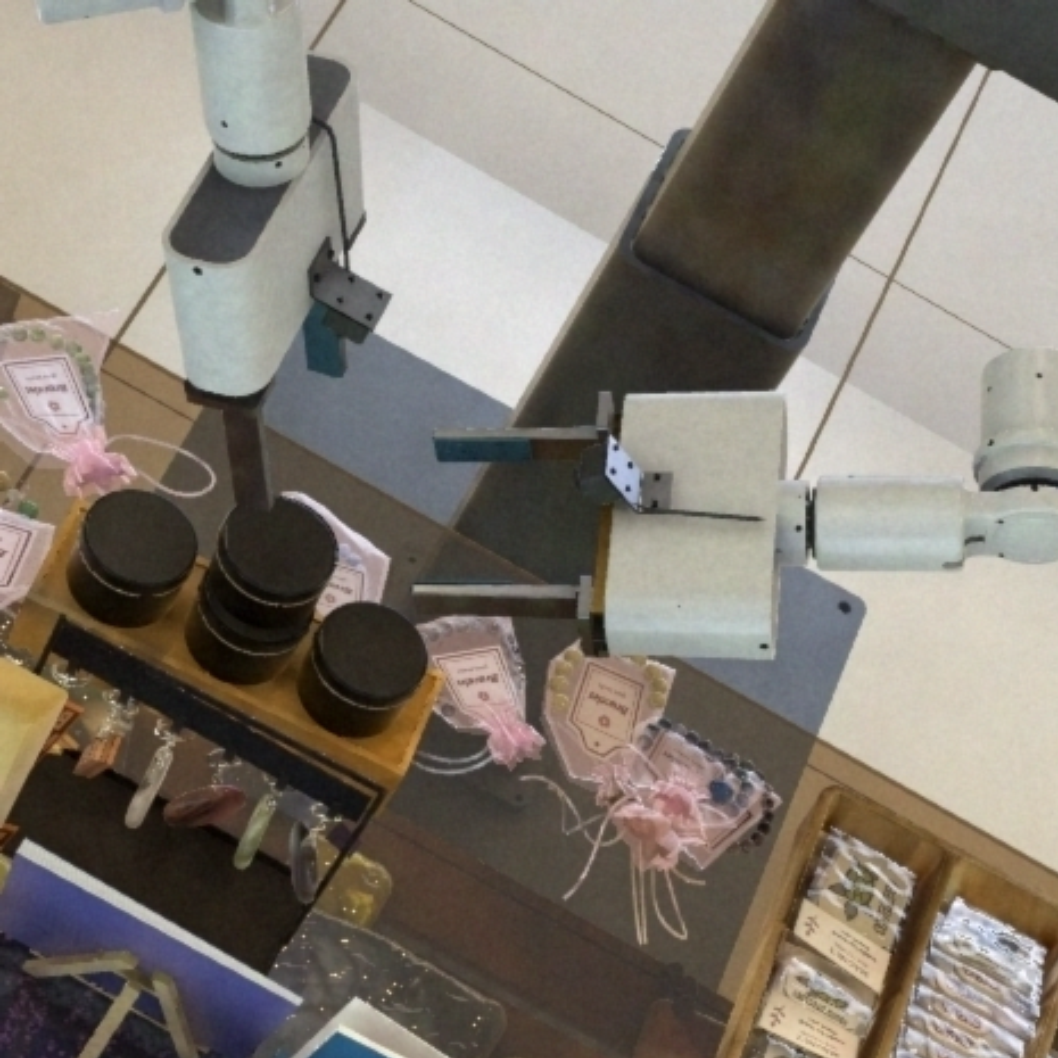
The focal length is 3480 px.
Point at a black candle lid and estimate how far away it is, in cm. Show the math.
Location: (269, 544)
Opposite edges: (221, 523), (331, 578)
Apparent span = √((331 − 221)² + (578 − 523)²) = 123 px
Actual span ≈ 6.7 cm
Depth = focal length × actual span ÷ apparent span = 3480 × 6.7 ÷ 123 = 189.6 cm
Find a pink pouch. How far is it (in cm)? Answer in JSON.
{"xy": [46, 392], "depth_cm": 206.1}
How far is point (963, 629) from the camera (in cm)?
340.5
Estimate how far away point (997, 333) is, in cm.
363.3
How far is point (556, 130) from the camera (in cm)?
353.6
